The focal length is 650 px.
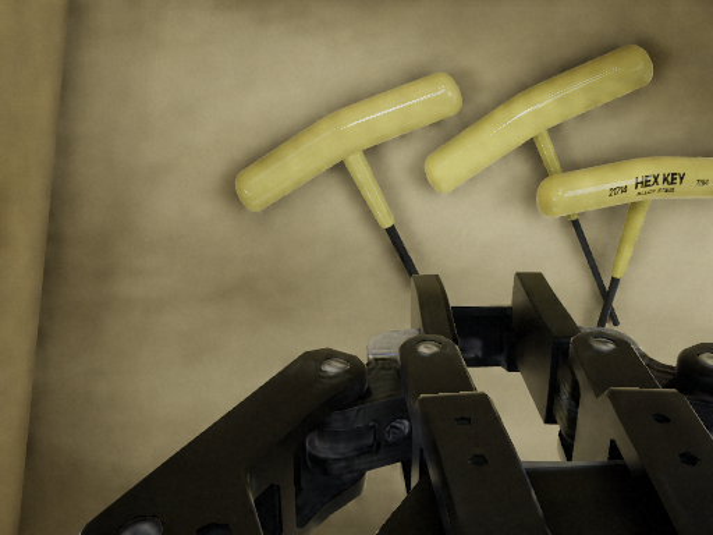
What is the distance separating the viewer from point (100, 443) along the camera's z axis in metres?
0.278

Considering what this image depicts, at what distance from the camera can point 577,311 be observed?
270 millimetres

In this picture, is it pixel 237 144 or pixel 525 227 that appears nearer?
pixel 237 144

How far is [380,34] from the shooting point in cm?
20.5

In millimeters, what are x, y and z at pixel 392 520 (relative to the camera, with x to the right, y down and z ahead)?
(5, 34, 89)

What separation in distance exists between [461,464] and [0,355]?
166 millimetres

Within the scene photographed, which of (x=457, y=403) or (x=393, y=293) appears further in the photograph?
(x=393, y=293)

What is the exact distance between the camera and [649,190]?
0.223 meters

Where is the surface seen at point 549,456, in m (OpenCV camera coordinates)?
(0.092, 0.090, 0.313)

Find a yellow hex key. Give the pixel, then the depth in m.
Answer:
[371,113], 0.204 m

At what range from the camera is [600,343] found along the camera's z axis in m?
0.126

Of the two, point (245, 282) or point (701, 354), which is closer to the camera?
point (701, 354)

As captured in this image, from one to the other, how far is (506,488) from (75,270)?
19.6 centimetres

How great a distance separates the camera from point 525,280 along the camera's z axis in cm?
16.1

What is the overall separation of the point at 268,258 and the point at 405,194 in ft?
0.183

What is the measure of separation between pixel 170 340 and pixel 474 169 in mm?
133

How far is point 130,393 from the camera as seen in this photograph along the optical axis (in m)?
0.266

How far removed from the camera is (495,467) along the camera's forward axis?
8.6 cm
